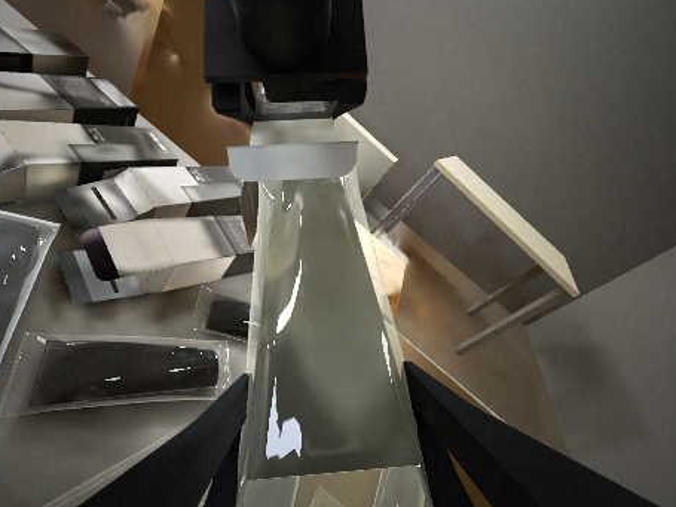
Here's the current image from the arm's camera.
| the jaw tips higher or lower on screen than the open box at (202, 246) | Lower |
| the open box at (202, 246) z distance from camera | 359 millimeters |
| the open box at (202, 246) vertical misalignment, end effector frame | Down: 41 millimeters |
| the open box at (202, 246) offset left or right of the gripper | Left: 127 millimeters |
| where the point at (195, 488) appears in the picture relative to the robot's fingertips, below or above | Below |
